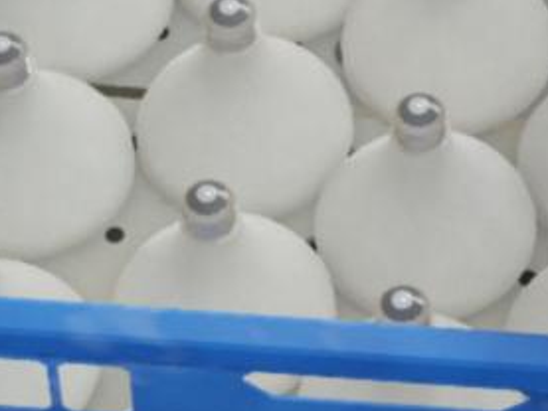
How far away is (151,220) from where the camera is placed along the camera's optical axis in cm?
206.4

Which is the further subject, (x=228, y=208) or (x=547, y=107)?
(x=547, y=107)

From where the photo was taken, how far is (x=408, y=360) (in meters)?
1.56

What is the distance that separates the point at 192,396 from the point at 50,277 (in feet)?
1.29

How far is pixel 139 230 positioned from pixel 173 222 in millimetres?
19

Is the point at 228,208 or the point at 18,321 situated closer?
the point at 18,321

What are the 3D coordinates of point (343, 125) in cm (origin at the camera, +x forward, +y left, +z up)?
(207.1, -3.8, 4.4)

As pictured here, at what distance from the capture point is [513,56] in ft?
6.80

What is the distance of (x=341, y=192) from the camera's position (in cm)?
202.8

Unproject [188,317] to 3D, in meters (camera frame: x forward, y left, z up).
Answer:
(1.577, 0.036, -0.047)

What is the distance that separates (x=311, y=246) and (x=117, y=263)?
0.11m

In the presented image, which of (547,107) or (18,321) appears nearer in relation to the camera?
(18,321)

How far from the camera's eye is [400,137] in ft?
6.43

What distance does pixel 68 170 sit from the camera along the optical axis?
203.8 centimetres

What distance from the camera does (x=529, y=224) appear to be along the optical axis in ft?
6.66

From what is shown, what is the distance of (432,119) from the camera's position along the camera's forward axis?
1.95 metres

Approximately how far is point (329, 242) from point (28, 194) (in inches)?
6.49

